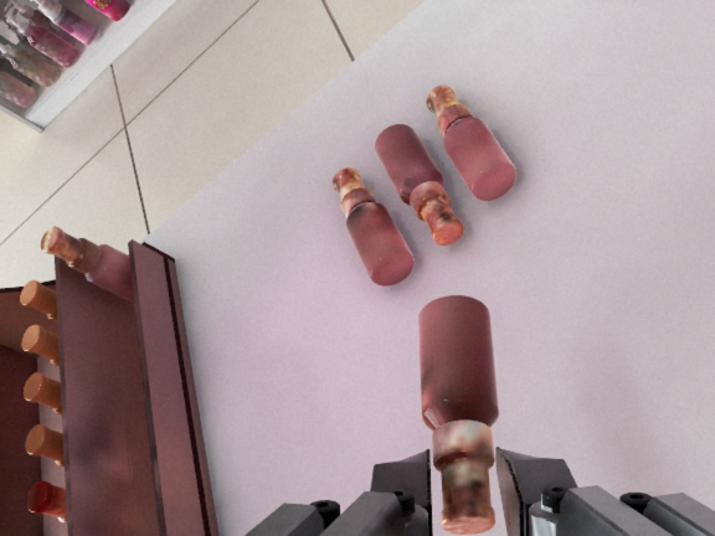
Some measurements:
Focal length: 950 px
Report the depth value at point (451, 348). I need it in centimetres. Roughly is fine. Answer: about 23 centimetres
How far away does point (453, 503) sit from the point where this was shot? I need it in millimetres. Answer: about 214 millimetres
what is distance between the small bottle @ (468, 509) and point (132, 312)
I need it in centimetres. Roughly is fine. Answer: about 29 centimetres
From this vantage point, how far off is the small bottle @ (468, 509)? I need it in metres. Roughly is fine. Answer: about 0.21 metres
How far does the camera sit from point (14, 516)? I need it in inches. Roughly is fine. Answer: about 17 inches
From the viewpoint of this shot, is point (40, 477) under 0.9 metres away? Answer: yes
